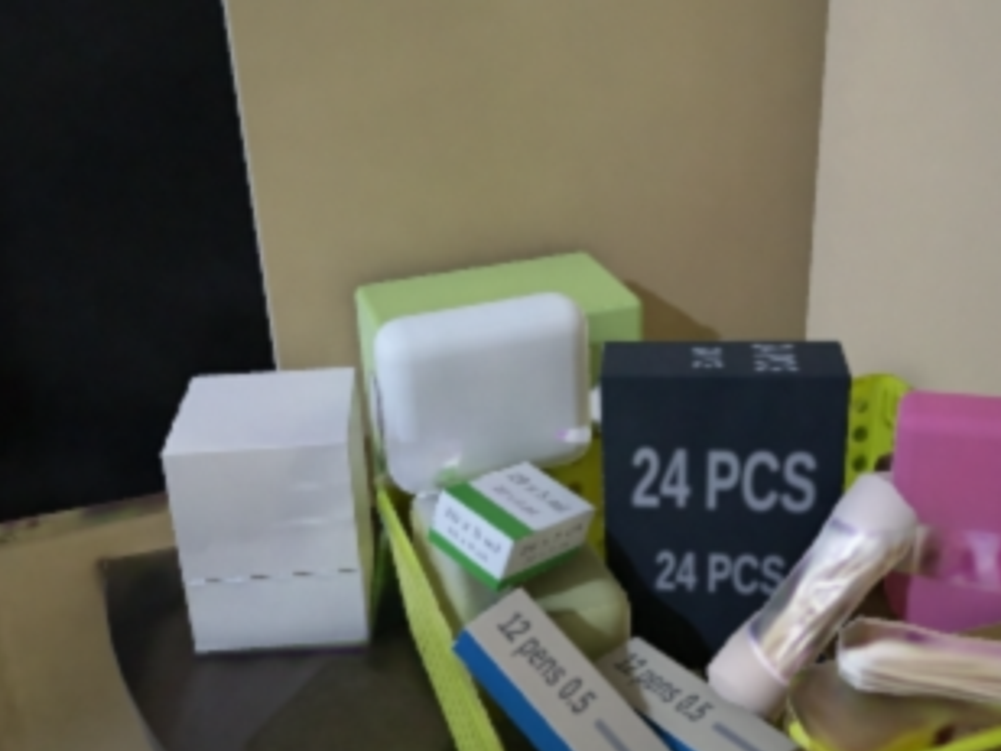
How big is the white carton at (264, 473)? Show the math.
Actual size ~ 8.9 cm
Edge pixels: (165, 481), (366, 466)
Size in pixels = sqrt((366 - 165)**2 + (481 - 466)**2) = 202 px
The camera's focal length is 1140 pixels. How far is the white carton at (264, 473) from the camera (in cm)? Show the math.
Distance = focal length * actual size / size in pixels = 1140 * 8.9 / 202 = 50.2 cm
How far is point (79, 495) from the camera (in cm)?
58.3
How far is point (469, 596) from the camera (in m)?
0.414
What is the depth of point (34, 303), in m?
0.539
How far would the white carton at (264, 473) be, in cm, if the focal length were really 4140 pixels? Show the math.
Distance = focal length * actual size / size in pixels = 4140 * 8.9 / 202 = 182.4 cm
